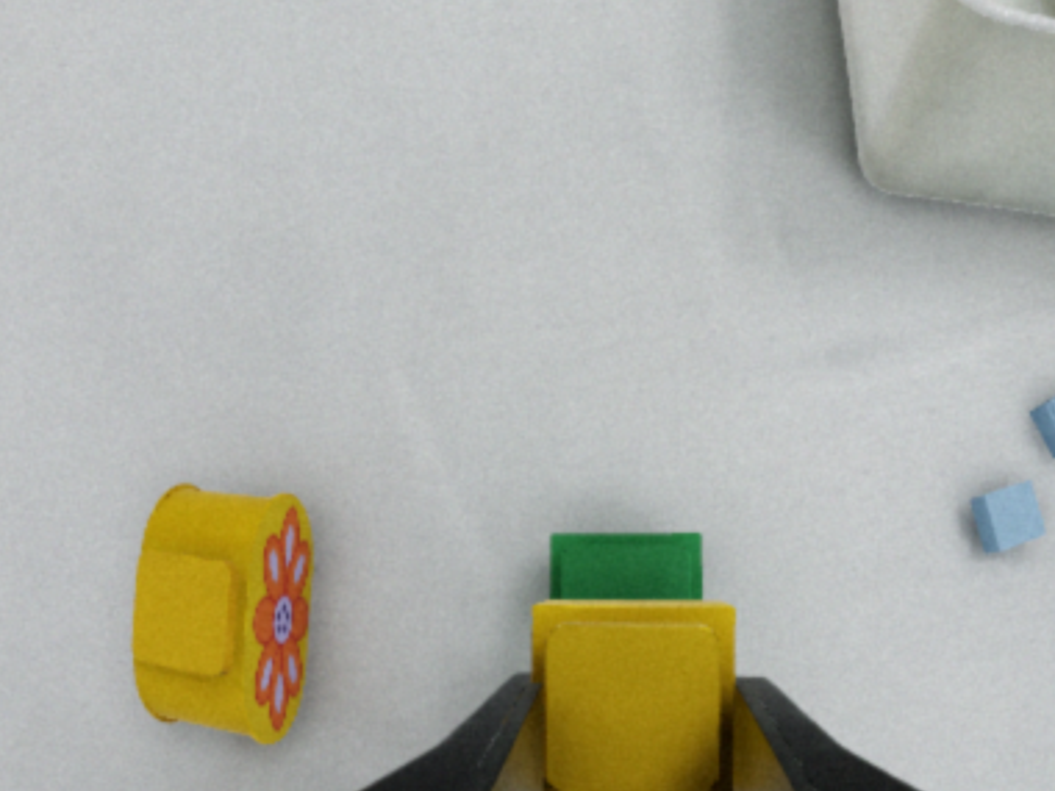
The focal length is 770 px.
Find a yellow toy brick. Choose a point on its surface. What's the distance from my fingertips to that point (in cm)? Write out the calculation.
Where the fingertips would meet: pixel (633, 668), depth ≈ 11.9 cm
Yellow toy brick: pixel (670, 709), depth ≈ 11.0 cm
Ahead = object depth - fingertip depth = 11.0 - 11.9 = -0.9 cm
Right of the fingertips ≈ 0.6 cm
Down from the fingertips ≈ 0.4 cm
Total distance = √(ahead² + right² + down²) = √((-0.9)² + 0.6² + 0.4²) = 1.2 cm
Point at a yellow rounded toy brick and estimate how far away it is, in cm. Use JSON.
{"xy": [229, 614], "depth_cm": 15.3}
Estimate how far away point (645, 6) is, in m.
0.234
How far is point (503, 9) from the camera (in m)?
0.234
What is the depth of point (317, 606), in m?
0.194
